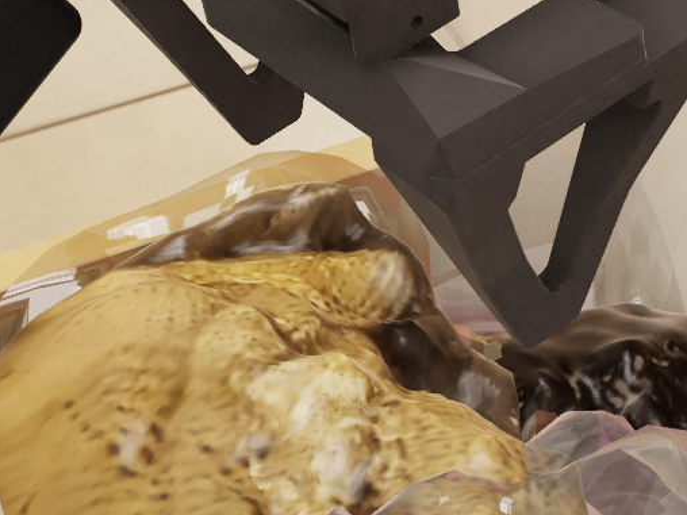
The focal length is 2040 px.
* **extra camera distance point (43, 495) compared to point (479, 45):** 0.216 m
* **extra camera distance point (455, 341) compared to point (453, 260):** 0.230 m
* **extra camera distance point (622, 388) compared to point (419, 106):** 0.271 m
